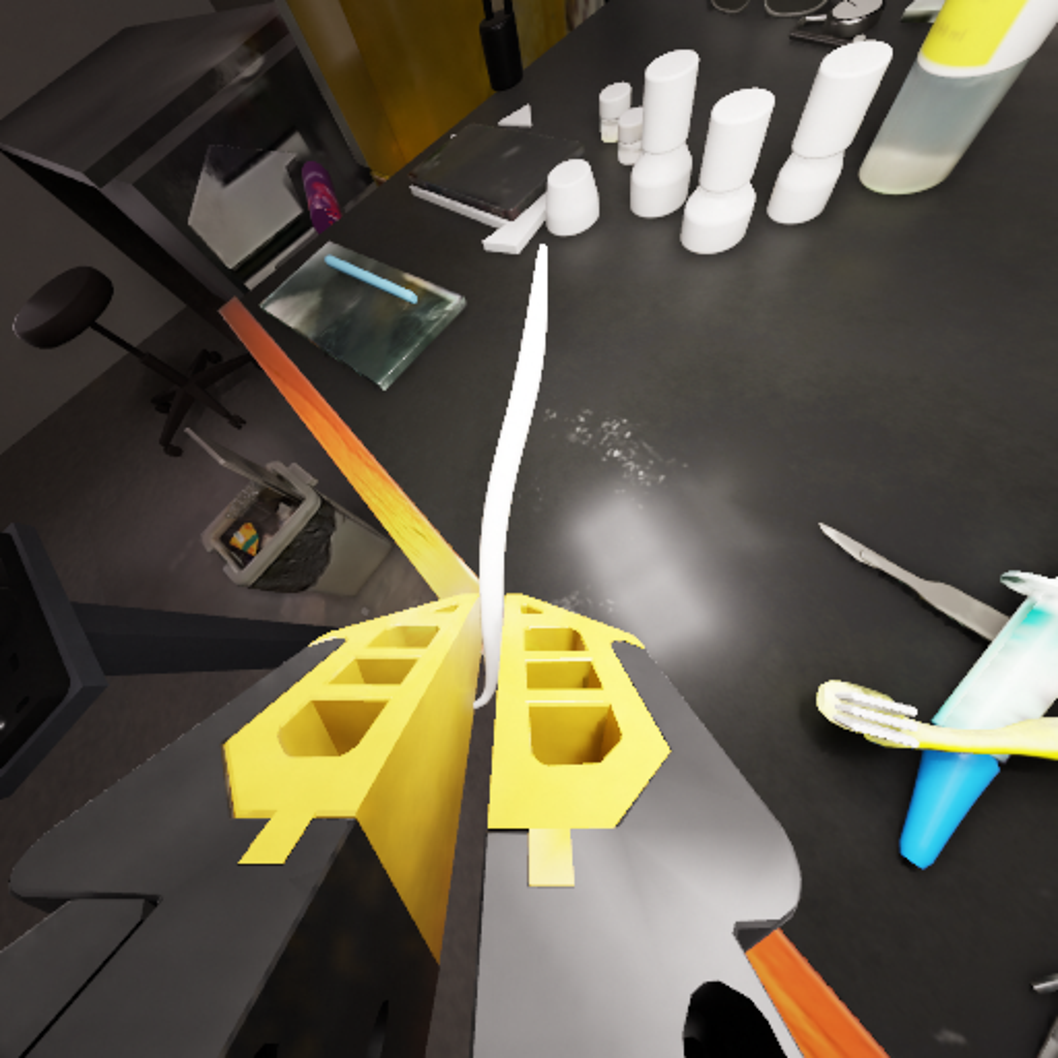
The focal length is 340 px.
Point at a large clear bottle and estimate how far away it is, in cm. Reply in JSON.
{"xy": [984, 69], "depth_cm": 16.0}
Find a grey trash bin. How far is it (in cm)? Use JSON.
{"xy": [339, 550], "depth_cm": 95.1}
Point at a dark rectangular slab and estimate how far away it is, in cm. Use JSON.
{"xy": [507, 191], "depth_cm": 27.4}
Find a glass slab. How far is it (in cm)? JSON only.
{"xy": [356, 331], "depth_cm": 27.1}
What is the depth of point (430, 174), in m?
0.311
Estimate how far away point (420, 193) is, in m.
0.326
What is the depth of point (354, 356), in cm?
26.1
